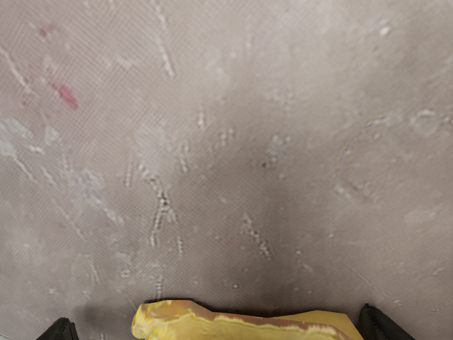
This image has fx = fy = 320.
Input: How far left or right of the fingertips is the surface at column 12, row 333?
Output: Left: 2.7 inches.
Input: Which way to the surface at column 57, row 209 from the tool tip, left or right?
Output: Left.
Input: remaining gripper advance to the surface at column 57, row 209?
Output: 0.2 inches.
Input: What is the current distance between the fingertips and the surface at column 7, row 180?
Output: 2.8 inches.
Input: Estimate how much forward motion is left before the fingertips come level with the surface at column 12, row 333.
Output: 0.3 inches.
